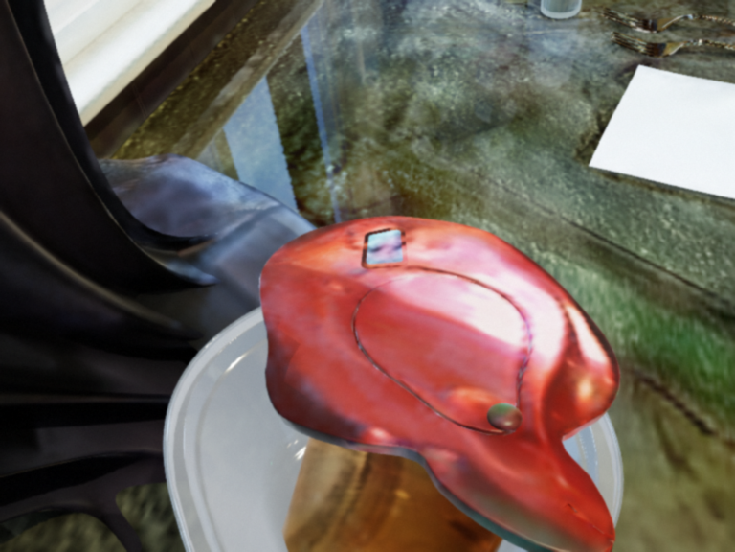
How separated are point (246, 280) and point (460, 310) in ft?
0.615

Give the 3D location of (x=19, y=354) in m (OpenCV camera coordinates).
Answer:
(-0.177, 0.040, 0.321)

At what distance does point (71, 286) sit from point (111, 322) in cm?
3.1

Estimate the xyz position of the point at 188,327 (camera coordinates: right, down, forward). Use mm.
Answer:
(-110, 31, 388)

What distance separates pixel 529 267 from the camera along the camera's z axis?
0.332m

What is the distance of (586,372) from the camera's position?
0.260 metres

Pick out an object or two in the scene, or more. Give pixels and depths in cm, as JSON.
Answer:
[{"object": "white paper sheet", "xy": [700, 122], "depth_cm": 52.6}, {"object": "red cover", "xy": [457, 308], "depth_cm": 29.4}, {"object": "dinner fork", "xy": [631, 20], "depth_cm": 64.8}]

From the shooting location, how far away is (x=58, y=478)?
1.158ft

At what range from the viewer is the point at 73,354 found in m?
0.353

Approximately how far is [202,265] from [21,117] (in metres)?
0.142

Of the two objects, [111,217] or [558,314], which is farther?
[111,217]

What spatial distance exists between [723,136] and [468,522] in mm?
392

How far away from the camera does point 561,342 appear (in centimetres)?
27.2

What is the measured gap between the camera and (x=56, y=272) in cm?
32.9

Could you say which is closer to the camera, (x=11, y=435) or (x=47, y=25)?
(x=11, y=435)

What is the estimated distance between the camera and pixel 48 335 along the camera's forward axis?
1.153 ft

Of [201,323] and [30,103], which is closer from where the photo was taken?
[30,103]

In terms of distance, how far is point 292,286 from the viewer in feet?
1.039
